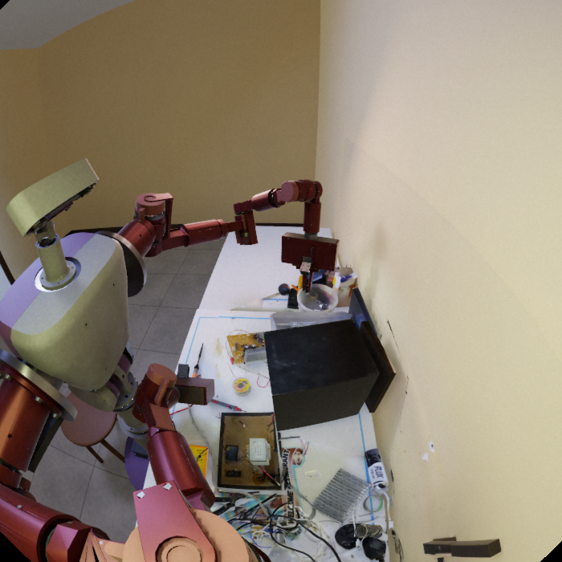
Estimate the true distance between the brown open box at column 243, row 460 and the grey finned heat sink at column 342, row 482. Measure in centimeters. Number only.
25
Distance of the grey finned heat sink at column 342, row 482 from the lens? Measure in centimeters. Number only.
51
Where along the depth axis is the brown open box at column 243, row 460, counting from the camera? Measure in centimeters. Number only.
56
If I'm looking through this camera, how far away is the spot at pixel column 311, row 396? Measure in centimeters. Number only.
52
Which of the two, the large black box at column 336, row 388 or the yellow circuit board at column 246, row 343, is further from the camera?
yellow circuit board
